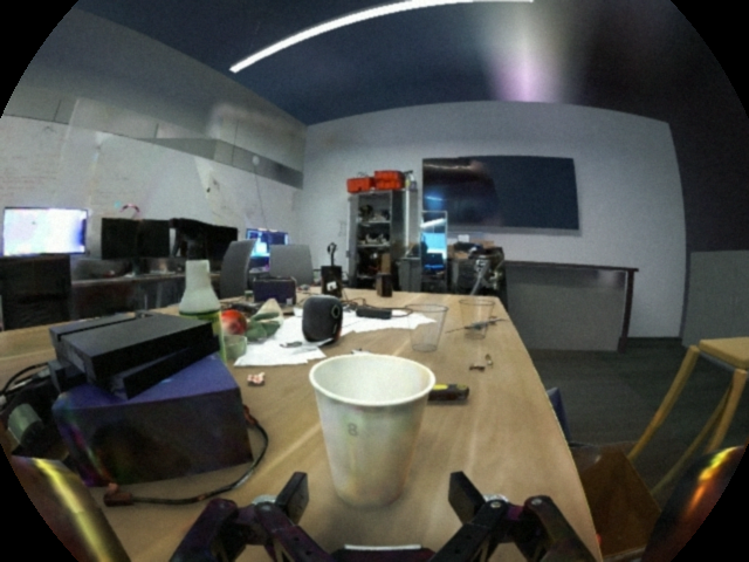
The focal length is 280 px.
Prompt: Would the hand remain short of the clear plastic cup at pixel 423,316 following a 75 centimeters forward move along its axis? (yes/no)
Response: no

Prompt: I need to point straight at the white sheet at pixel 269,353. How much left/right, how much up/down, in cm?
Response: left: 21.2, up: 3.3

Prompt: Ignoring left-right and up-down, how far ahead of the fingers along the gripper's pointing direction is the white sheet at pixel 269,353, in cm?
Response: 37.7

Prompt: L/R offset to point 206,356 from the tips, in cm?
Response: left: 18.7

